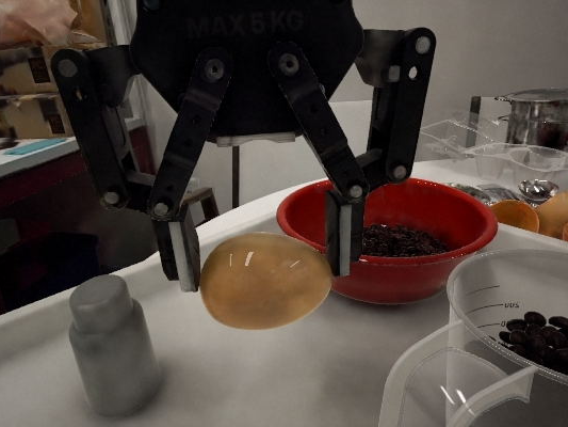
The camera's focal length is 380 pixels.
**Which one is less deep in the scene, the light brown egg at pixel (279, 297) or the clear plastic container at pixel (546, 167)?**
The light brown egg

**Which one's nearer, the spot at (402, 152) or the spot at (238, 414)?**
The spot at (402, 152)

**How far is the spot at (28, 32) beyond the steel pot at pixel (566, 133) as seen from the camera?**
Approximately 0.447 meters

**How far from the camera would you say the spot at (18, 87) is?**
Approximately 0.999 meters

